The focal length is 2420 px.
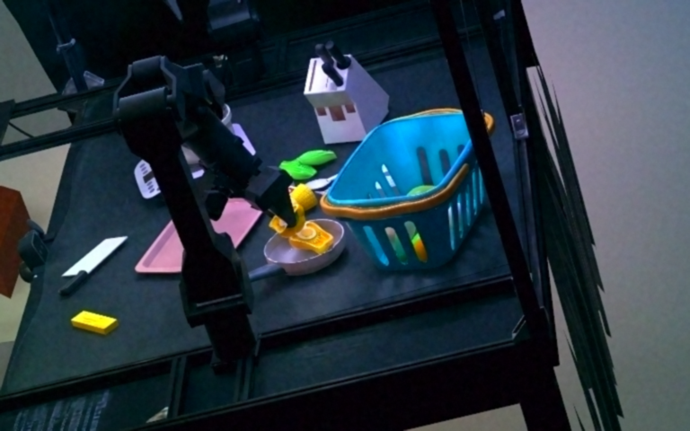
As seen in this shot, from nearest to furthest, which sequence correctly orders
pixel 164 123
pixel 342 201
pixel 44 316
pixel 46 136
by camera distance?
pixel 164 123 → pixel 342 201 → pixel 44 316 → pixel 46 136

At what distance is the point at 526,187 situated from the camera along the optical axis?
3360 millimetres

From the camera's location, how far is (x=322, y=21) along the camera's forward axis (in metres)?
4.145

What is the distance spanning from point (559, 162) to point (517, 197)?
601mm

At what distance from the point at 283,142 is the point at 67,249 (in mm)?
382

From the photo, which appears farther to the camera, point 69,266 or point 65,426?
point 69,266

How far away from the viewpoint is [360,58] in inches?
155.55

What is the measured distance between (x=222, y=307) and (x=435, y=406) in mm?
304

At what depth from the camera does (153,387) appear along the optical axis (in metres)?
3.201

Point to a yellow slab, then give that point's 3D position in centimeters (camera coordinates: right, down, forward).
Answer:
(86, 319), at (-36.3, 14.6, 340.8)

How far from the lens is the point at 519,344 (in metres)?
2.988

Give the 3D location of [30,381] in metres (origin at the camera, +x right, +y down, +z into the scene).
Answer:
(-0.431, 0.227, 3.314)

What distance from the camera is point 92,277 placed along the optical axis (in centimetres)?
354.6

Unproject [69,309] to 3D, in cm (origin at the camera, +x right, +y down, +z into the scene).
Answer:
(-39.5, 13.5, 347.5)

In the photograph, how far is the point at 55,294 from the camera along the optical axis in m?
3.533

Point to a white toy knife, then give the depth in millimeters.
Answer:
[92,260], 3579 millimeters

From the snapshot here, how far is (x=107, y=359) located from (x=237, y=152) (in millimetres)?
334

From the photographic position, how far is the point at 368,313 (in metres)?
3.171

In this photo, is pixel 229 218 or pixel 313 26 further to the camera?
pixel 313 26
